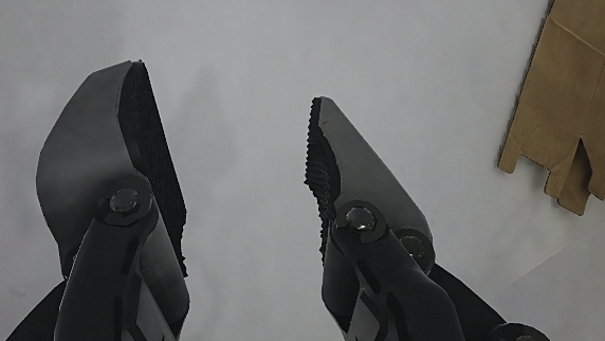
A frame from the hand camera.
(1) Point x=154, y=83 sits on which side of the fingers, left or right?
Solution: left
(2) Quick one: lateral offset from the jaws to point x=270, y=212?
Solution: 0.010 metres to the right
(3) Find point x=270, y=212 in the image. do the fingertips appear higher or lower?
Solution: higher
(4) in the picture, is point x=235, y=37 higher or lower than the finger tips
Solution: higher
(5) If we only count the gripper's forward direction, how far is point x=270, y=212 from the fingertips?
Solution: 0.054 metres
